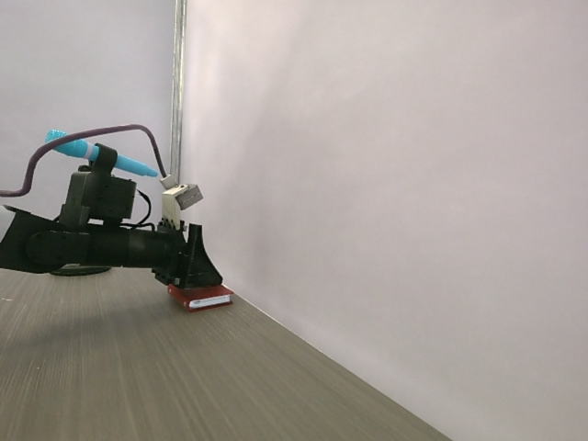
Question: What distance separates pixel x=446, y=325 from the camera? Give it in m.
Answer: 0.254 m

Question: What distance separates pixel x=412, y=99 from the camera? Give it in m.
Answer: 0.284 m

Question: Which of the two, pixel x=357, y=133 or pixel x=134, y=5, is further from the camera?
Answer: Pixel x=134, y=5

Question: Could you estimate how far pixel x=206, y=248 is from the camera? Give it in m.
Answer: 0.773 m

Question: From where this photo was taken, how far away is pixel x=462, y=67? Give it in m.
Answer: 0.246 m

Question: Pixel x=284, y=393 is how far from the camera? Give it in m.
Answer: 0.254 m

